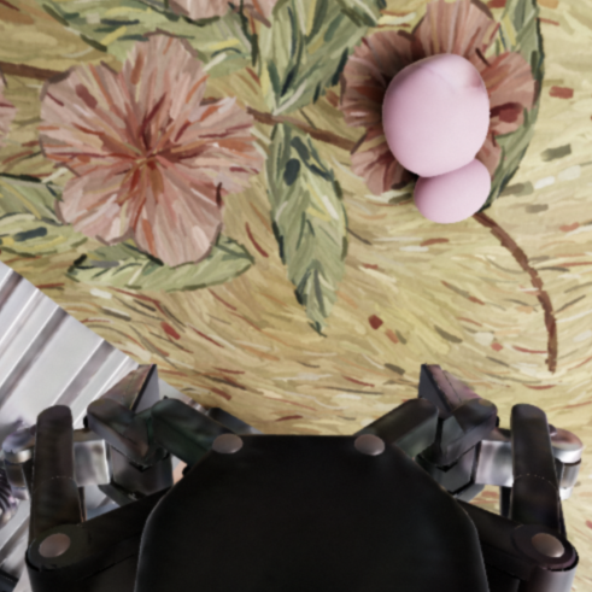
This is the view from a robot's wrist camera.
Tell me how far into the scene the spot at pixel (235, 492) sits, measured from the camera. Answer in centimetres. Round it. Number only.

10

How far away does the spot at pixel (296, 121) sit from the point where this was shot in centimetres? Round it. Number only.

34

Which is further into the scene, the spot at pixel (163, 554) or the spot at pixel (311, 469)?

spot at pixel (311, 469)

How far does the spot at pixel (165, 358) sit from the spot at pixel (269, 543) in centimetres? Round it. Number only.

31

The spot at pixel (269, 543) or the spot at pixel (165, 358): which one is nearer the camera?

spot at pixel (269, 543)

